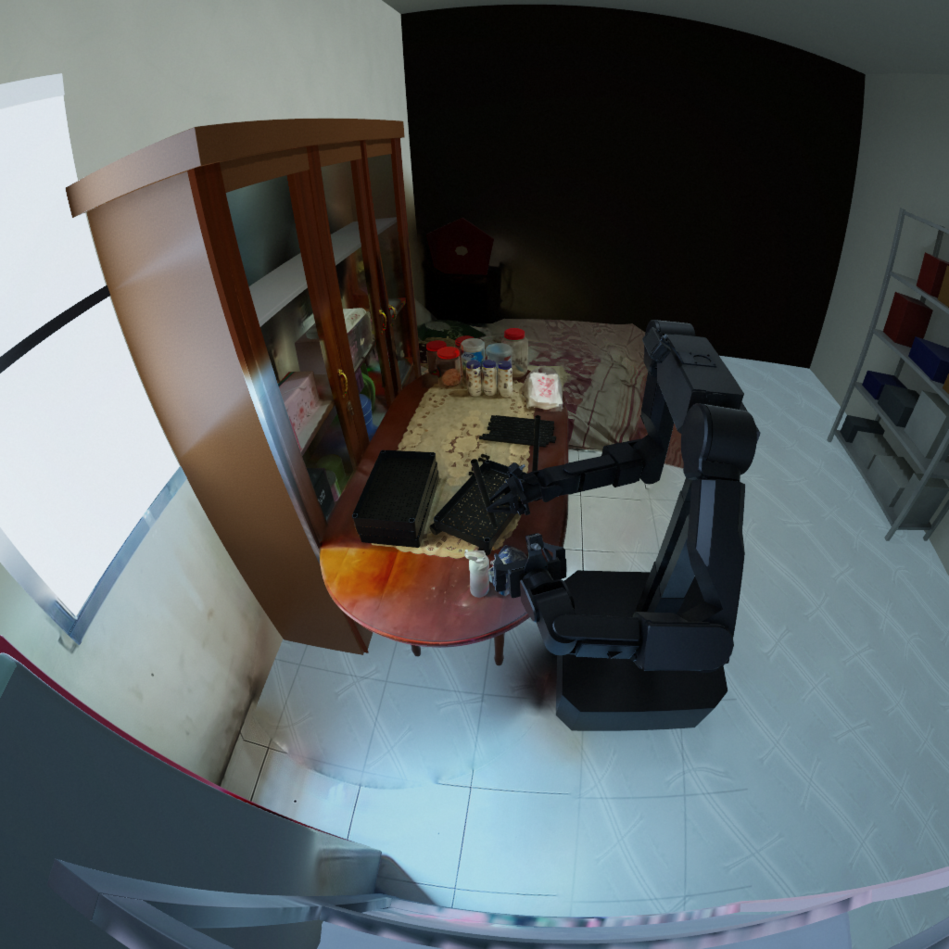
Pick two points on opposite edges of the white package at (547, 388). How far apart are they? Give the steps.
Actual span: about 16.9 cm
Opposite edges: (522, 388), (562, 388)
Span in the image = 562 - 522 = 40 px
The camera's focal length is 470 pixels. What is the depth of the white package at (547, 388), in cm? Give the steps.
Depth = focal length * actual span / span in the image = 470 * 16.9 / 40 = 198.6 cm
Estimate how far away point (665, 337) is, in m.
0.858
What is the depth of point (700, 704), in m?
1.343
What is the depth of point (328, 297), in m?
1.301
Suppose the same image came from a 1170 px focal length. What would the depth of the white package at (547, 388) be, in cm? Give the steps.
Depth = focal length * actual span / span in the image = 1170 * 16.9 / 40 = 494.3 cm
